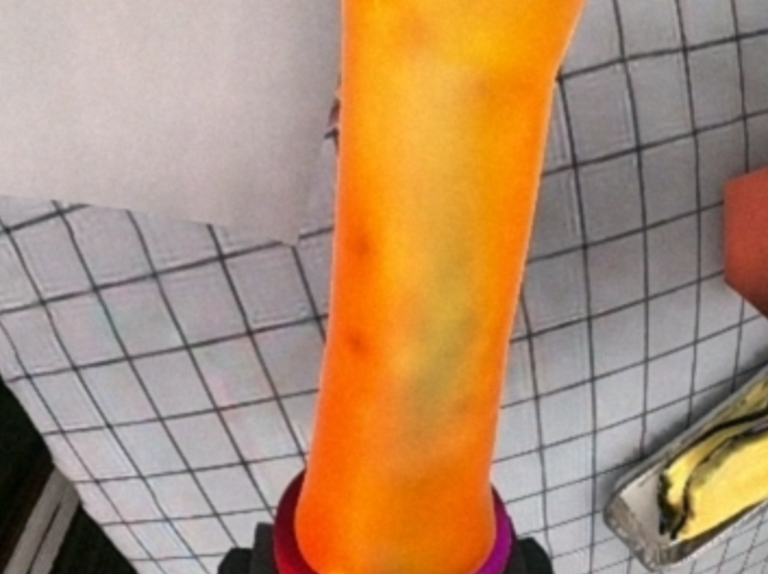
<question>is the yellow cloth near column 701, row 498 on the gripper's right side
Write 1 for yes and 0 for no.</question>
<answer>1</answer>
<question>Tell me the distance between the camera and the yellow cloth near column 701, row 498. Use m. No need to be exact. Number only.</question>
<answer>0.33</answer>
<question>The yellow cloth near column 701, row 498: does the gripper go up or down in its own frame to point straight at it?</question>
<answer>down</answer>
